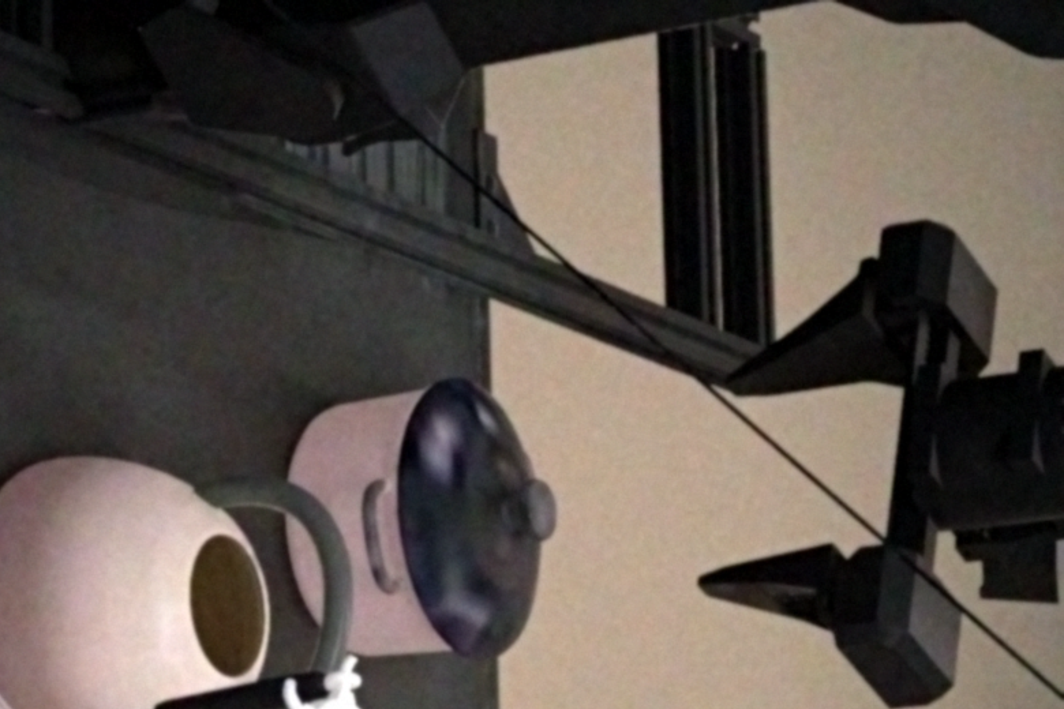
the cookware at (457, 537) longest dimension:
11 cm
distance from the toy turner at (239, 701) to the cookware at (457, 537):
35 cm
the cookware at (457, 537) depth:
192 cm
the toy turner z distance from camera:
158 cm
